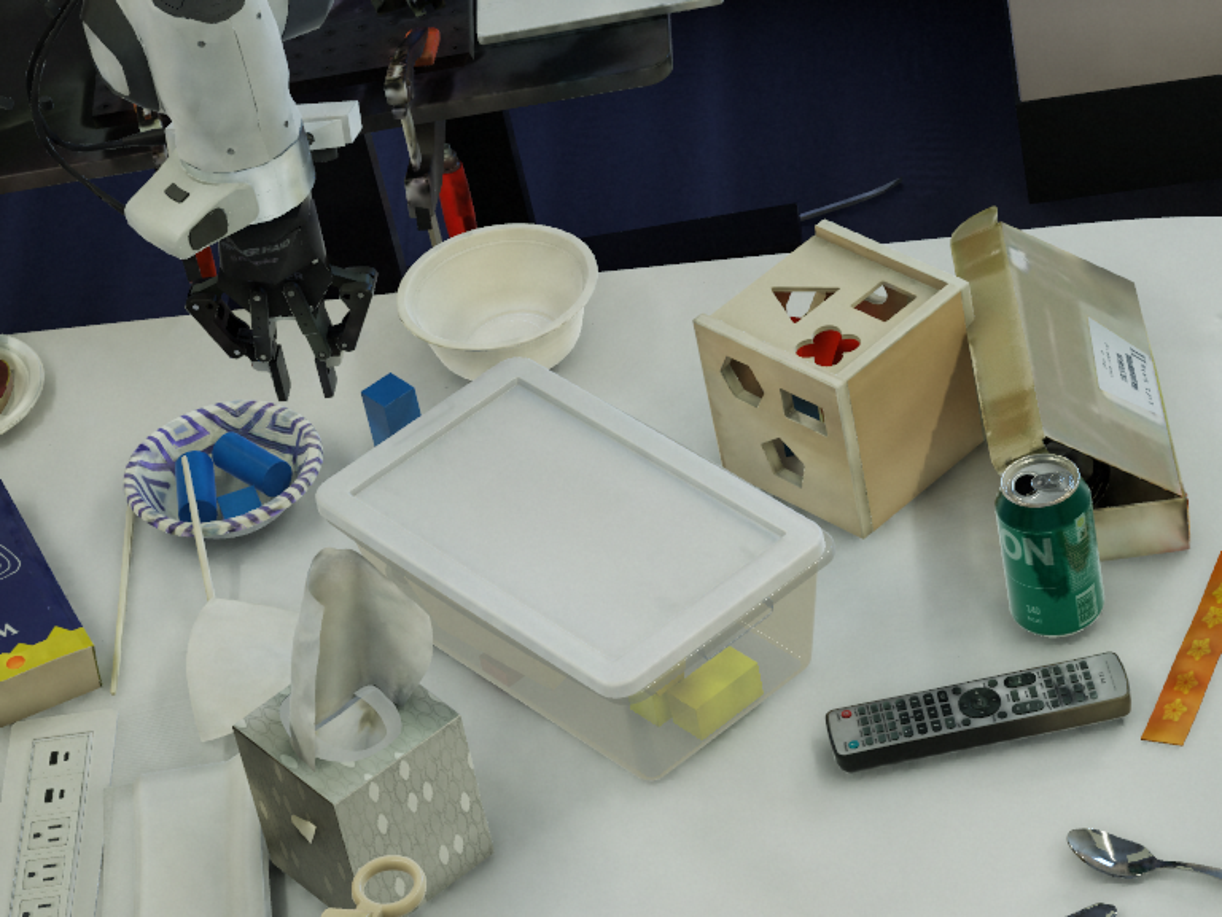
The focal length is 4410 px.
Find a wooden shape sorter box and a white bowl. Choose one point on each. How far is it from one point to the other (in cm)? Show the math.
Wooden shape sorter box: at (847, 464), depth ~ 309.8 cm
White bowl: at (549, 277), depth ~ 340.4 cm
Gap in the image plane ~ 25.7 cm
Depth gap = 340.4 - 309.8 = 30.6 cm
Distance = sqrt(gap in the image plane**2 + depth gap**2) = sqrt(25.7**2 + 30.6**2) = 40.0 cm
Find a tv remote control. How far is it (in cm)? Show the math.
Position in the image: (937, 734)
Edge pixels: (830, 744), (1129, 681)
Size in pixels = sqrt((1129 - 830)**2 + (744 - 681)**2) = 306 px
True size ~ 20.4 cm
Distance from the camera = focal length * true size / size in pixels = 4410 * 20.4 / 306 = 294.0 cm
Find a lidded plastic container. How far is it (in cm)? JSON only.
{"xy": [683, 543], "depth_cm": 298.3}
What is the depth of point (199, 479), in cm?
327.3
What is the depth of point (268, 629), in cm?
313.3
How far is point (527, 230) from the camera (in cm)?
339.8
